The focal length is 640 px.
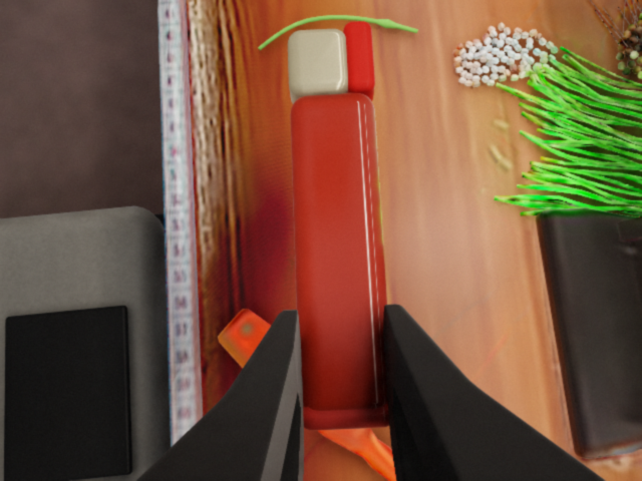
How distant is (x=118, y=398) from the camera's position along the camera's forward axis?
2.490ft

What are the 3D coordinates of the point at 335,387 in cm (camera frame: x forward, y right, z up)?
(11.5, 0.3, -2.7)

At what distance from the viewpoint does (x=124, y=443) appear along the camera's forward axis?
0.748 metres

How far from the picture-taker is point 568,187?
245 millimetres

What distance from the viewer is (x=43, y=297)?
0.793m

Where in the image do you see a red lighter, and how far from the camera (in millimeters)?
(337, 154), 125 millimeters

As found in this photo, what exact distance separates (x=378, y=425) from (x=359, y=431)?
111 mm

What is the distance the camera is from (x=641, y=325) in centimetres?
22.6

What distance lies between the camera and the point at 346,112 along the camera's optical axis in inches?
5.00

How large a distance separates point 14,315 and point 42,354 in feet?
0.212

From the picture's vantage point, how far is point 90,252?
805 millimetres

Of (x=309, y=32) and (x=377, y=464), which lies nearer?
(x=309, y=32)

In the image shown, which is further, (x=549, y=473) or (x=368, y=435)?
(x=368, y=435)

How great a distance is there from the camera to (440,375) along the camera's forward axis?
0.084 m

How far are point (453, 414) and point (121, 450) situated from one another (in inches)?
29.58

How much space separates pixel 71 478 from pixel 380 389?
2.419ft

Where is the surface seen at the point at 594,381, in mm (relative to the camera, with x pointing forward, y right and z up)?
(222, 95, -49)

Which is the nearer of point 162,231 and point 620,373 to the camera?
point 620,373
